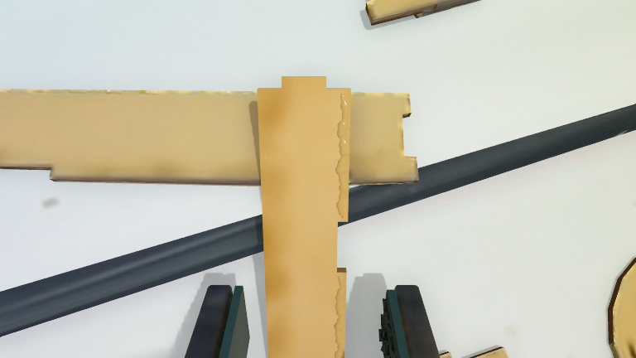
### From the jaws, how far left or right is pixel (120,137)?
That's 0.049 meters left.

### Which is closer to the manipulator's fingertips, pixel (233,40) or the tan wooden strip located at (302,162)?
Go with the tan wooden strip located at (302,162).

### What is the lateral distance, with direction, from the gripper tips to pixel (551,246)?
0.073 meters right or so.

